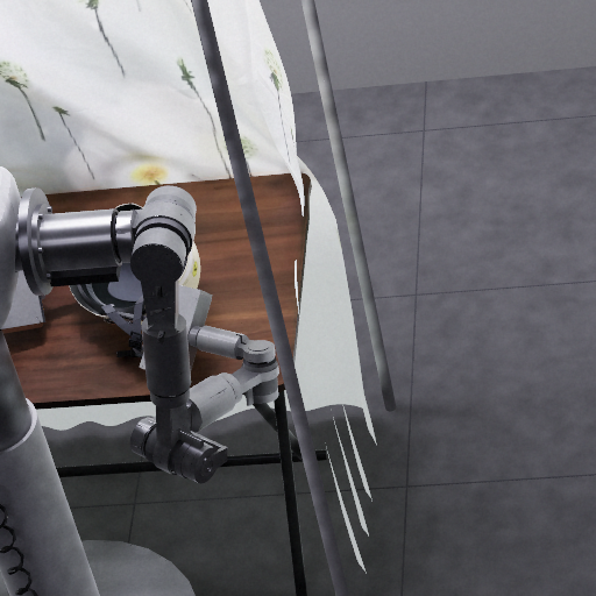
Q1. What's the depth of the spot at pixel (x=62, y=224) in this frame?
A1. 3.9 m

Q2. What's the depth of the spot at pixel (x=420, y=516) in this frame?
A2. 5.1 m

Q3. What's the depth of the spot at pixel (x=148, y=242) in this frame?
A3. 3.8 m

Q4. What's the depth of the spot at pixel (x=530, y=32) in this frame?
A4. 6.1 m

